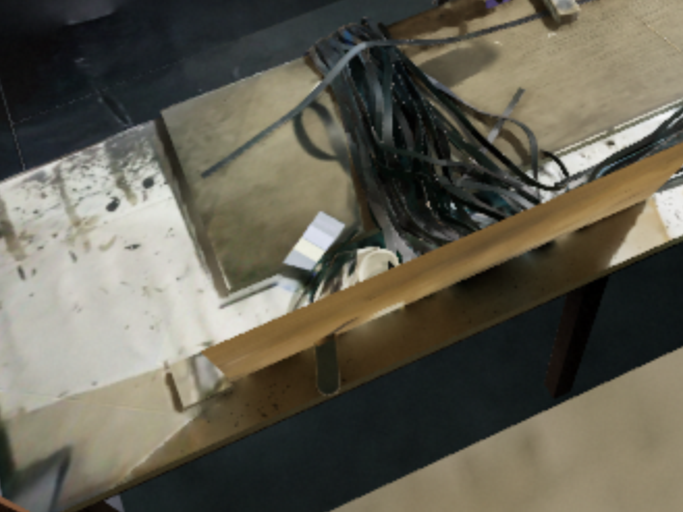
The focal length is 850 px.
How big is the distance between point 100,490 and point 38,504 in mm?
113

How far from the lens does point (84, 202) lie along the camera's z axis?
6.152 feet

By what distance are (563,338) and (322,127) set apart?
76.0cm

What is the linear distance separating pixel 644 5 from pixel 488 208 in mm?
681

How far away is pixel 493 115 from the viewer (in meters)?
1.82

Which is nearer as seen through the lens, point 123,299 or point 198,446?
point 198,446

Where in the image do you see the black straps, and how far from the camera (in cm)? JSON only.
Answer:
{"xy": [594, 173], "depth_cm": 173.4}

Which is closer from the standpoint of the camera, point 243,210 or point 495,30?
point 243,210

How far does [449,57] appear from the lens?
6.350 ft

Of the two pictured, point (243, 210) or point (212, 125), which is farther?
point (212, 125)

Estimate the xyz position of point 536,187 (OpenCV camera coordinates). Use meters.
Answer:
(0.394, -0.139, 1.712)

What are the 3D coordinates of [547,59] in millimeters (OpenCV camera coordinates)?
(460, -442, 1901)

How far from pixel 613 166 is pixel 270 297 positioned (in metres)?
0.76

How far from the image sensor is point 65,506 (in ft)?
5.07

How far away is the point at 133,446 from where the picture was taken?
1.58m

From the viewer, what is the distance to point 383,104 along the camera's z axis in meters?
1.82

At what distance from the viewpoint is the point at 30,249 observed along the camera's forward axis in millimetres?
1829

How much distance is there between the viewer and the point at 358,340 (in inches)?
64.43
